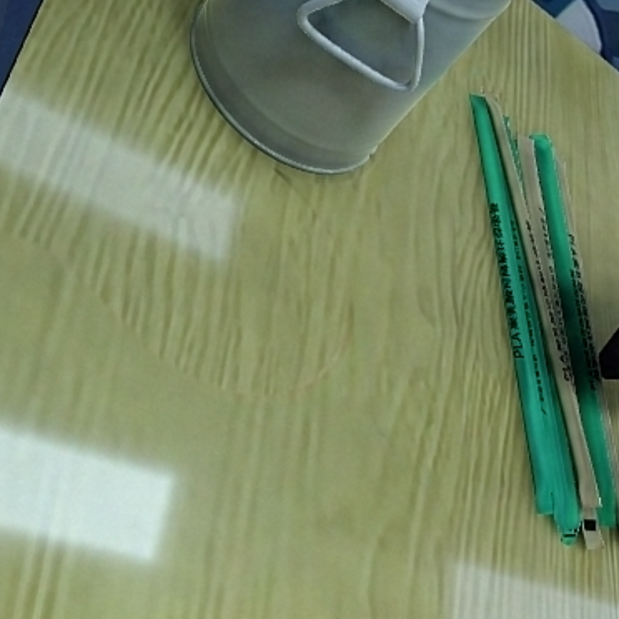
Input: what is distance of pixel (501, 606) to the camera
Roughly is fine.
Output: It's roughly 30 centimeters from the lens.
Input: what is distance of the green straw at (516, 308) to the camera
Roughly is fine.
Output: It's roughly 38 centimeters from the lens.
Input: what is distance of the white metal bucket at (395, 0) to the camera
Roughly is fine.
Output: It's roughly 27 centimeters from the lens.
Input: what is distance of pixel (428, 495) to the camera
Roughly is fine.
Output: It's roughly 31 centimeters from the lens.
Input: what is distance of pixel (320, 130) to the camera
Roughly is fine.
Output: It's roughly 33 centimeters from the lens.
Input: what is distance of pixel (17, 107) to the camera
Roughly is fine.
Output: It's roughly 30 centimeters from the lens.
Input: What's the camera depth reading for pixel (45, 558)? Roughly is fine.
Output: 23 centimeters, roughly.
Input: Looking at this photo, is pixel (165, 133) or pixel (135, 576) farther from where the picture was taken?
Output: The more distant is pixel (165, 133).
